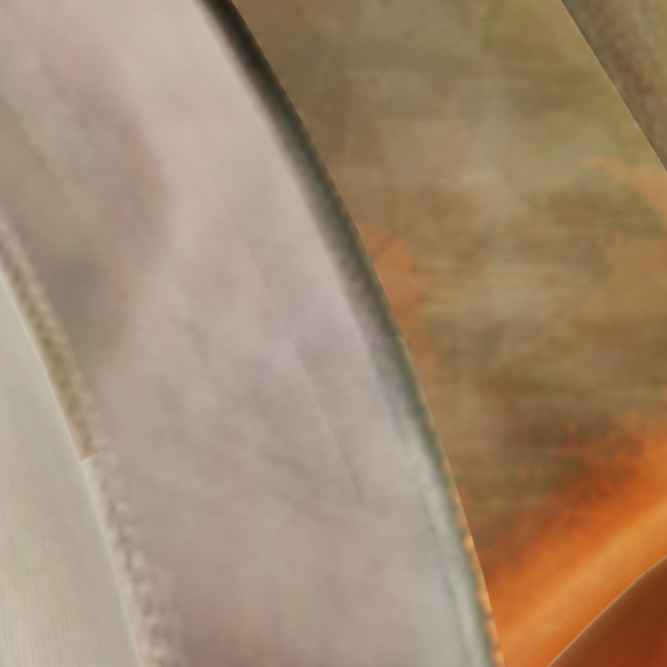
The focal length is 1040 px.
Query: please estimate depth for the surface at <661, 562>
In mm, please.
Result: About 159 mm.
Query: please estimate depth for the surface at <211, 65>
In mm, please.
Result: About 73 mm.
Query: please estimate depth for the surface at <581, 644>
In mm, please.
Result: About 152 mm.
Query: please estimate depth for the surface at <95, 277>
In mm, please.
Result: About 71 mm.
